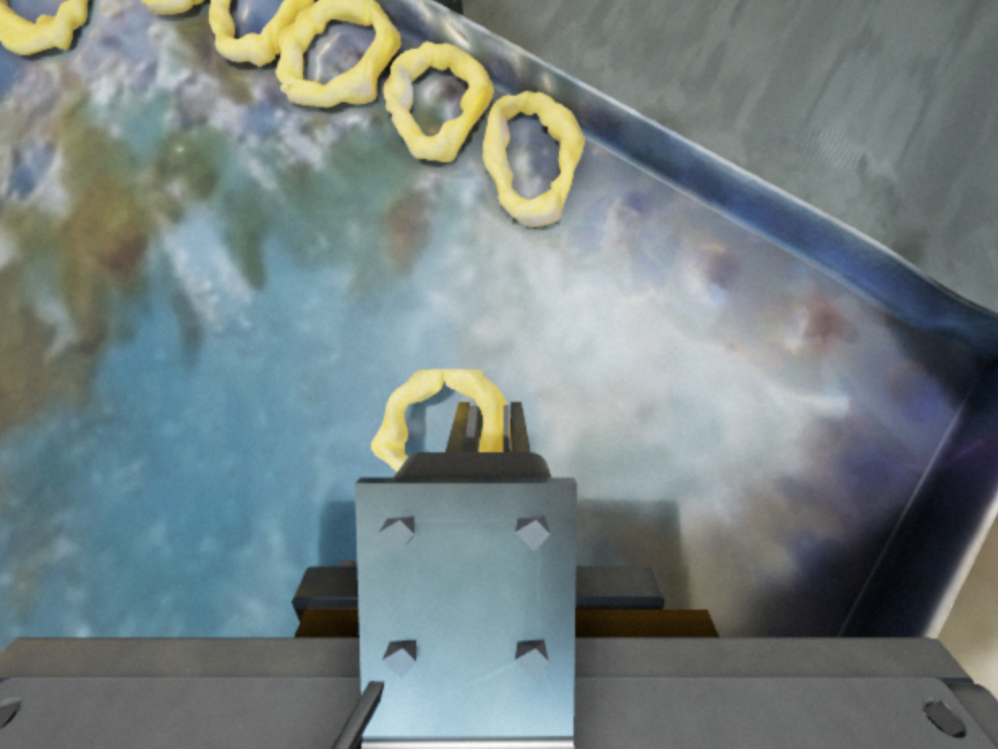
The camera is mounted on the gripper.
**Question:** Where does the yellow dough ring @ (33, 38) sit laterally compared with the fingertips, in meters? Answer in a sentence.
**Answer:** It's 0.226 m left.

**Question:** The yellow dough ring @ (33, 38): how far above or below the gripper axis, as the wrist camera sees it, in meters? Answer in a sentence.
**Answer:** That's 0.136 m up, gripper frame.

**Question:** Depth estimate for the yellow dough ring @ (33, 38), please. Give it in meters. Answer in a sentence.
**Answer:** The depth is 0.198 m.

